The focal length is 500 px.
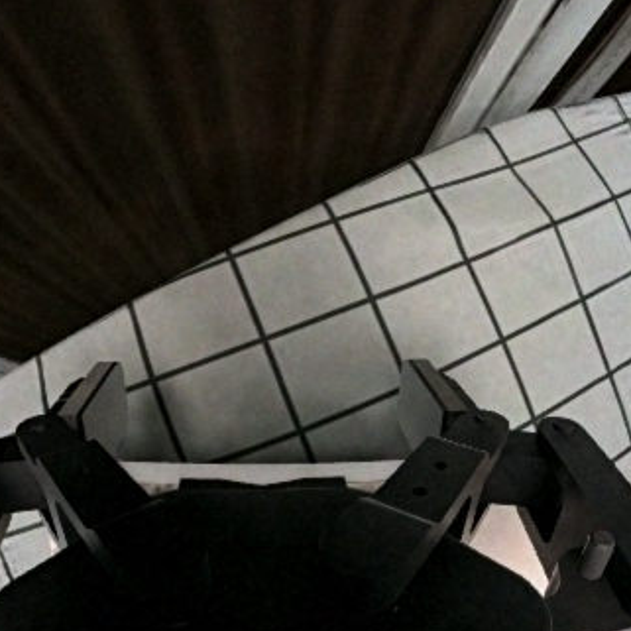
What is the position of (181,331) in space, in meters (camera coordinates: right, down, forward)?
(-0.053, 0.006, 0.191)

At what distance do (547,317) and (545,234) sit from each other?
0.04 metres

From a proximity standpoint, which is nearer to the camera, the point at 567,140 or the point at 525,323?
the point at 525,323

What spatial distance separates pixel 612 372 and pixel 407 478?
0.17m

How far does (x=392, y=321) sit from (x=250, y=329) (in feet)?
0.19

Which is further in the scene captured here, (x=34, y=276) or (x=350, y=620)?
(x=34, y=276)

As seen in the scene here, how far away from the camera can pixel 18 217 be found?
0.27m

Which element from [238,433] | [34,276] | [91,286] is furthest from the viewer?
[91,286]

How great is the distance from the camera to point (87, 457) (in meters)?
0.08

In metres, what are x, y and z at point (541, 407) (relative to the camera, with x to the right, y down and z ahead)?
(0.098, 0.039, 0.198)

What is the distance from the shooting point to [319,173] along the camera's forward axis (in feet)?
1.04

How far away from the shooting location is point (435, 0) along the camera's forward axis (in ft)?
0.59

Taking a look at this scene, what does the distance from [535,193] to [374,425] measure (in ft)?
0.43

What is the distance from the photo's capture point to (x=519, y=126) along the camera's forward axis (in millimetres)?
228

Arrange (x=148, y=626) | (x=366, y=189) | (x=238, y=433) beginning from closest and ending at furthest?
(x=148, y=626)
(x=238, y=433)
(x=366, y=189)

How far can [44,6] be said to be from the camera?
131mm

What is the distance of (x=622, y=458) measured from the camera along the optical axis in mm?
196

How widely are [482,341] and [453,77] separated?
5.57 inches

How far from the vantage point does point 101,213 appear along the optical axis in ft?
0.98

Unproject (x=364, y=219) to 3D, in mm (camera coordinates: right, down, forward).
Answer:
(21, -41, 209)

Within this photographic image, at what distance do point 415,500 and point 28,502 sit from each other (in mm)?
85

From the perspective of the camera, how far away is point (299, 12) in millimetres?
171

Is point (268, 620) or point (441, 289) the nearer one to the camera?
point (268, 620)
